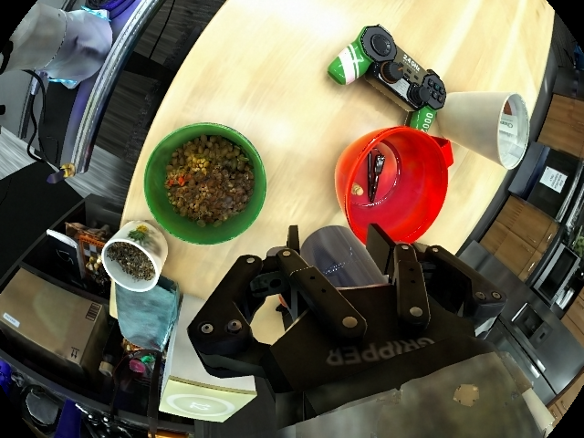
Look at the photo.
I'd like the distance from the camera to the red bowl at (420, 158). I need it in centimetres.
Maybe 25.5 cm.

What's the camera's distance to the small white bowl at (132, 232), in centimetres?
It's roughly 22.9 cm from the lens.

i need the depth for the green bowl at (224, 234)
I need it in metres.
0.233 m or so.

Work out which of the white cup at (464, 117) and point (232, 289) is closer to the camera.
Point (232, 289) is closer to the camera.

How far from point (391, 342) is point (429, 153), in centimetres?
Just about 24.5 cm.

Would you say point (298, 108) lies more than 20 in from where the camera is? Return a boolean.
False

